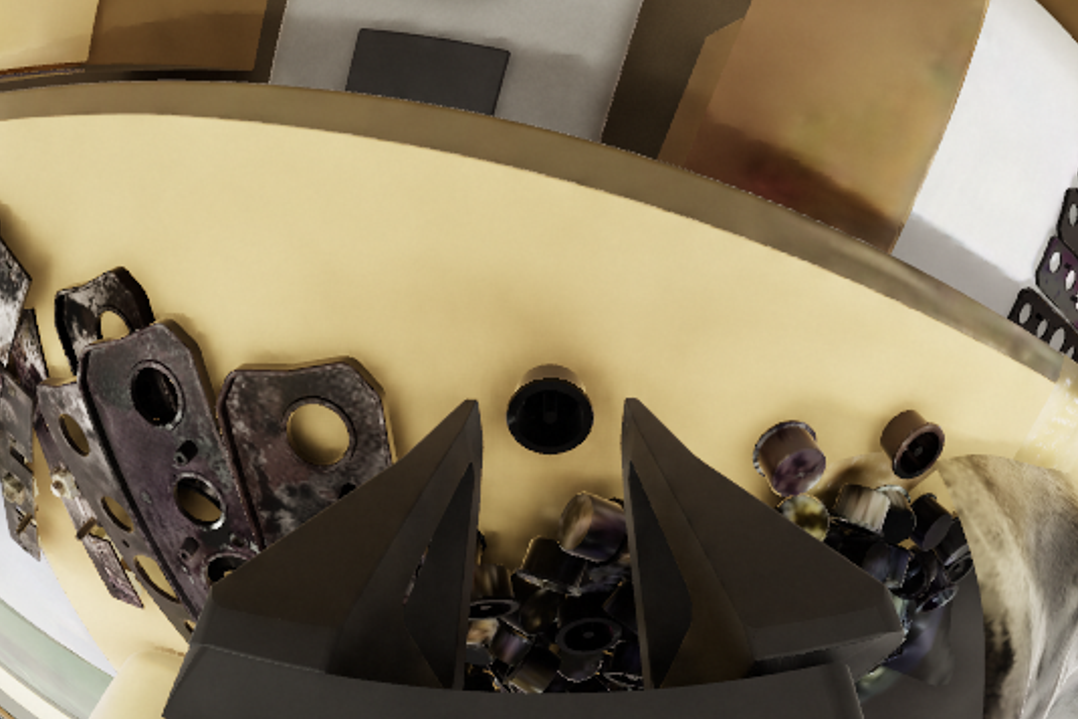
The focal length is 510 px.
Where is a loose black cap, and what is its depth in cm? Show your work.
Pixel: (537, 423)
Opposite edges: (550, 363), (550, 454)
Span in the image = 454 - 363 = 91 px
Real span ~ 2.2 cm
Depth = focal length * real span / span in the image = 510 * 2.2 / 91 = 12.3 cm
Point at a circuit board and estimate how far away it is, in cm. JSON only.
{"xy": [7, 287], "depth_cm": 8.8}
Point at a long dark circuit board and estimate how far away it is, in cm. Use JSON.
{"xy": [17, 487], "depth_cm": 12.5}
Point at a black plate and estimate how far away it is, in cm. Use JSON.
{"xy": [164, 447], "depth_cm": 11.9}
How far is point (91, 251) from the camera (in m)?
0.101
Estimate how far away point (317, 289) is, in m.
0.113
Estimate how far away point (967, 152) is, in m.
0.246
